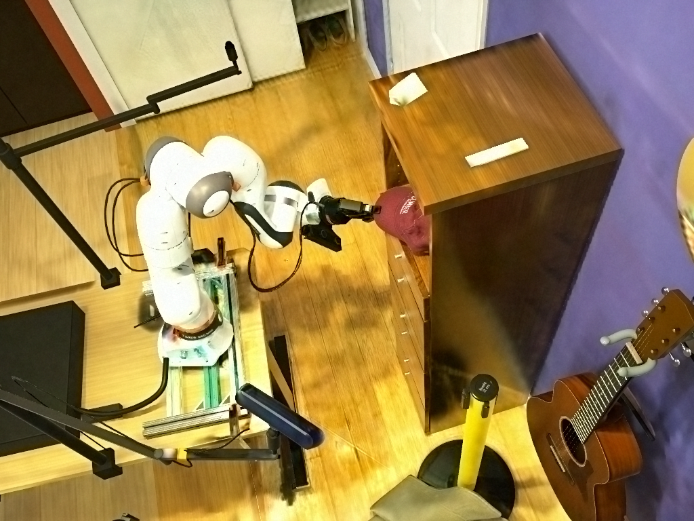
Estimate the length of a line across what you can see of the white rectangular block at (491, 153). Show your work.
Actual span ≈ 12.3 cm
Edges: (467, 162), (525, 142)
Span in pixels = √((525 - 467)² + (162 - 142)²) = 61 px
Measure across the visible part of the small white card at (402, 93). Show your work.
Actual span ≈ 7.7 cm
Edges: (390, 102), (420, 81)
Span in pixels = √((420 - 390)² + (102 - 81)²) = 37 px
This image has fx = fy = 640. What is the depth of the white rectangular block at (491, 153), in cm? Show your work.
Depth = focal length · actual span / span in pixels = 640 · 12.3 / 61 = 129.0 cm
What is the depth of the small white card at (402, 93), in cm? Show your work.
Depth = focal length · actual span / span in pixels = 640 · 7.7 / 37 = 133.2 cm
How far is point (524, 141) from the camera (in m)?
1.277
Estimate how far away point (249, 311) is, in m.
2.002
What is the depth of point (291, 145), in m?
3.356
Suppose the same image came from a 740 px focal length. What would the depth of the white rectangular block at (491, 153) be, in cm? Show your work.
Depth = focal length · actual span / span in pixels = 740 · 12.3 / 61 = 149.2 cm
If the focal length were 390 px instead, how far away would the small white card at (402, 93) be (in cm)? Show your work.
Depth = focal length · actual span / span in pixels = 390 · 7.7 / 37 = 81.2 cm
